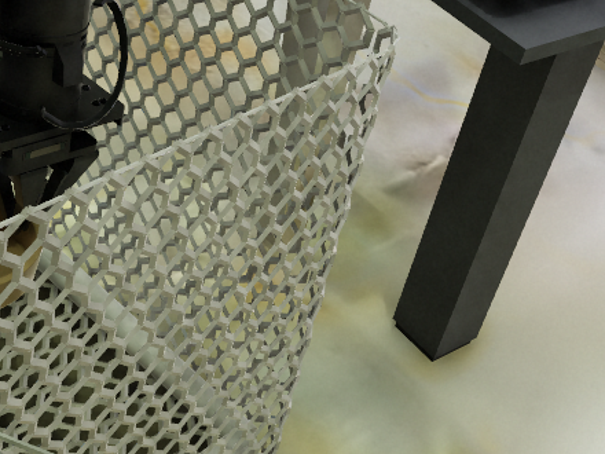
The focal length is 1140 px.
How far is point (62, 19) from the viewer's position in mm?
669

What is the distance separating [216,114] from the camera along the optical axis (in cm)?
77.1

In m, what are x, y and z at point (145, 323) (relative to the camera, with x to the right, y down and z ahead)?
(-0.079, 0.049, 0.571)

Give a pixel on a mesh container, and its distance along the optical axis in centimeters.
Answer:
[110,399], 59.1 centimeters

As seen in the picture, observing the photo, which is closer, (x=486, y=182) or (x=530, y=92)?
(x=530, y=92)

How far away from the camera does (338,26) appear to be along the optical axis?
0.67 meters

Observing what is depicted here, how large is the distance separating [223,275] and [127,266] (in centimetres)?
9.6

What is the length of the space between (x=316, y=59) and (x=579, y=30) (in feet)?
0.79

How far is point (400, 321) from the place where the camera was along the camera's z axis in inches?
40.69

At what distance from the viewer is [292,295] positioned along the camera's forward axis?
700 mm

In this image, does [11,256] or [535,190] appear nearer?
[11,256]

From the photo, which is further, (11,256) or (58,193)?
(58,193)

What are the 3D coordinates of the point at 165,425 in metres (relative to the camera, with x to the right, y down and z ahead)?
(-0.080, 0.116, 0.665)

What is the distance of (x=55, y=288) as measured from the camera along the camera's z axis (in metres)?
0.95

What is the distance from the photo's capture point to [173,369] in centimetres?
62.9

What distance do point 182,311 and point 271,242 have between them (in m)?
0.49

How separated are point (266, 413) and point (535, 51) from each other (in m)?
0.30

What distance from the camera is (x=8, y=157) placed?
69.1cm
